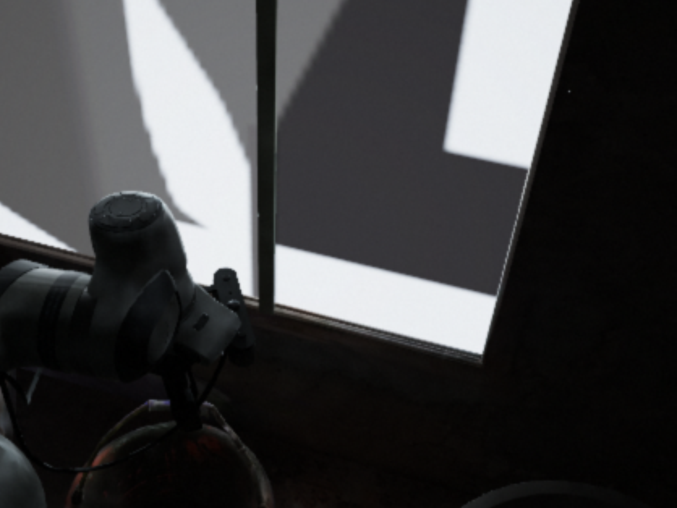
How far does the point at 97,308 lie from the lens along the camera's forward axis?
0.81 m

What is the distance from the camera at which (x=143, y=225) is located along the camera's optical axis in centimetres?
83.2

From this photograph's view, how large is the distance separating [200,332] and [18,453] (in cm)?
28.5

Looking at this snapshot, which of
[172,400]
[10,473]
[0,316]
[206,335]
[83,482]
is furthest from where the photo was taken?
[83,482]

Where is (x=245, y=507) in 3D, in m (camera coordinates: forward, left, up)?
(1.349, 0.140, -0.382)

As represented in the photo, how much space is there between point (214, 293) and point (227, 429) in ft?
0.85

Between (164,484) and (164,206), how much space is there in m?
0.70

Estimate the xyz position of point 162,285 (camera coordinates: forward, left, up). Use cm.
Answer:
(84.5, 16.6, -3.0)

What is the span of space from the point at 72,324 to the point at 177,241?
0.13 m

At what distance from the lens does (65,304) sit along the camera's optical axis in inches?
32.06

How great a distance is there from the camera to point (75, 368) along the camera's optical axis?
32.57 inches

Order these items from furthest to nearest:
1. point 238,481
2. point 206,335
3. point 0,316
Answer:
point 238,481
point 206,335
point 0,316

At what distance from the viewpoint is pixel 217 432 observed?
1370mm

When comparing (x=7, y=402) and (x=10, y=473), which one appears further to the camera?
(x=7, y=402)

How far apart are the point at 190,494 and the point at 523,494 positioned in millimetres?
524

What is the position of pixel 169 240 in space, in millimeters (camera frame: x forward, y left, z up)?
(861, 163, 13)

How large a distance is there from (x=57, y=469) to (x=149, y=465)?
450 millimetres

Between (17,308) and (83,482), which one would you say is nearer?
(17,308)

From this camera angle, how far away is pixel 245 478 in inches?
52.82

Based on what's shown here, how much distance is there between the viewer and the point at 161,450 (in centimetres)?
138.2

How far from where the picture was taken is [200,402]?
997 mm

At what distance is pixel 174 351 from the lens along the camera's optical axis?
0.94 metres

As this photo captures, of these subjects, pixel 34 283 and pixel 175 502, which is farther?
pixel 175 502
